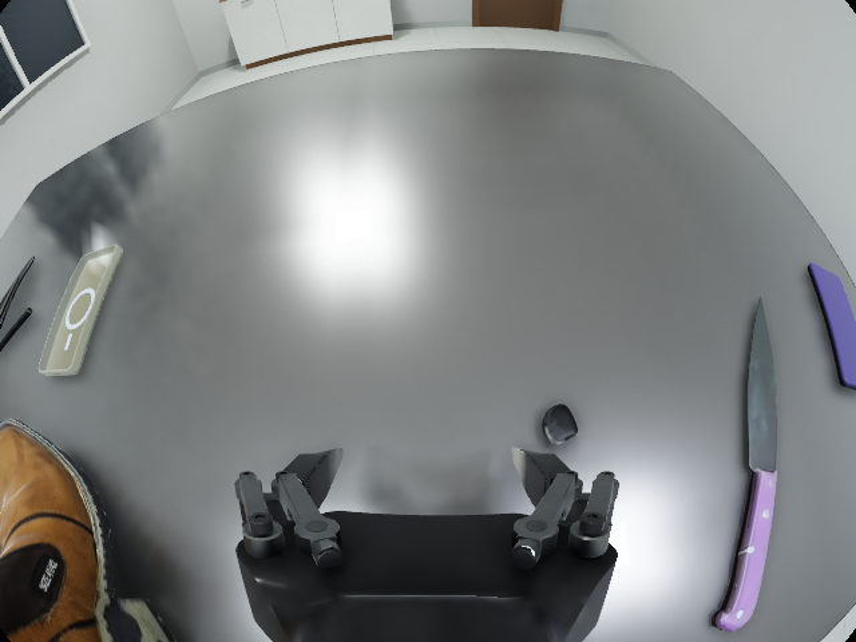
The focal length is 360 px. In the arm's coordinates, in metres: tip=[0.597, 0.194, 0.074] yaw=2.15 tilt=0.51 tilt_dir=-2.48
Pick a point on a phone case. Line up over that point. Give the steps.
Phone case: pixel (88, 301)
Going straight down, the gripper lands at: (428, 455)
Gap right in the image ≈ -0.371 m
Gap up in the image ≈ 0.125 m
Image right, in the arm's axes = (cos(yaw), sin(yaw)) = (cos(2.15), sin(2.15)) = (-0.547, 0.837)
Image up, in the arm's axes = (-sin(yaw), cos(yaw)) = (-0.837, -0.547)
Move = gap right * image right + gap up * image up = -0.371 * (-0.547, 0.837) + 0.125 * (-0.837, -0.547) = (0.098, -0.379) m
New position = tip + move = (0.597, 0.194) + (0.098, -0.379) = (0.695, -0.185) m
Length of the move = sqrt(0.098^2 + (-0.379)^2) = 0.391 m
Lined up already (within 0.02 m)? 0.391 >= 0.02, so no
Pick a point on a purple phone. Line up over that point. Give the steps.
Purple phone: pixel (835, 324)
Going straight down, the gripper lands at: (428, 455)
Gap right in the image ≈ 0.430 m
Gap up in the image ≈ 0.067 m
Image right, in the arm's axes = (cos(yaw), sin(yaw)) = (cos(2.15), sin(2.15)) = (-0.547, 0.837)
Image up, in the arm's axes = (-sin(yaw), cos(yaw)) = (-0.837, -0.547)
Move = gap right * image right + gap up * image up = 0.430 * (-0.547, 0.837) + 0.067 * (-0.837, -0.547) = (-0.291, 0.323) m
New position = tip + move = (0.597, 0.194) + (-0.291, 0.323) = (0.306, 0.517) m
Length of the move = sqrt((-0.291)^2 + 0.323^2) = 0.435 m
Lined up already (within 0.02 m)? 0.435 >= 0.02, so no
